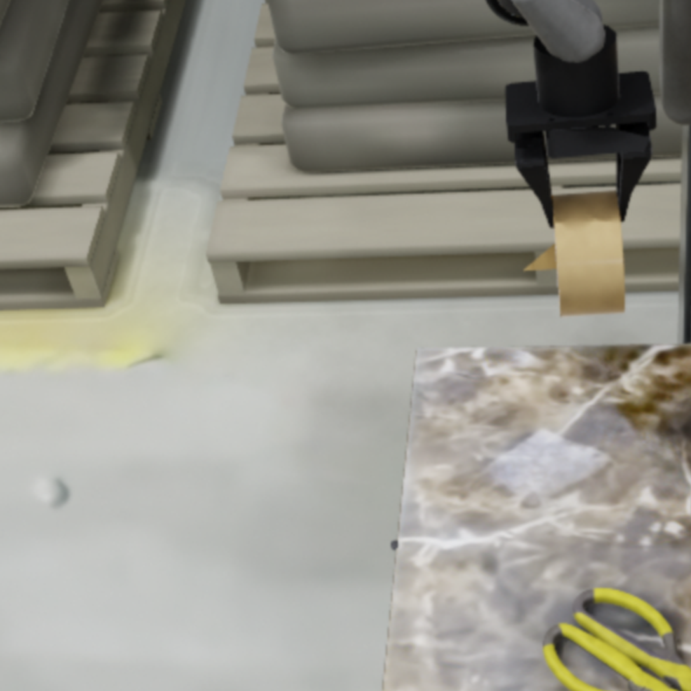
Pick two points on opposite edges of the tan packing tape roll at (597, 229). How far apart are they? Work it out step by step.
Actual span ≈ 8.9 cm
Edges: (569, 193), (577, 315)
Span in pixels = √((577 - 569)² + (315 - 193)²) = 122 px
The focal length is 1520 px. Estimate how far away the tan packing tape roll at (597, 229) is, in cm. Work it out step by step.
Distance from the camera = focal length × actual span / span in pixels = 1520 × 8.9 / 122 = 110.9 cm
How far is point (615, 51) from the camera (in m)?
1.028
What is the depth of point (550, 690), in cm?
112.3
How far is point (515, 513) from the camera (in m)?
1.236
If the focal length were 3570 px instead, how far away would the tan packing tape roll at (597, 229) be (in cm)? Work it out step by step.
Distance from the camera = focal length × actual span / span in pixels = 3570 × 8.9 / 122 = 260.4 cm
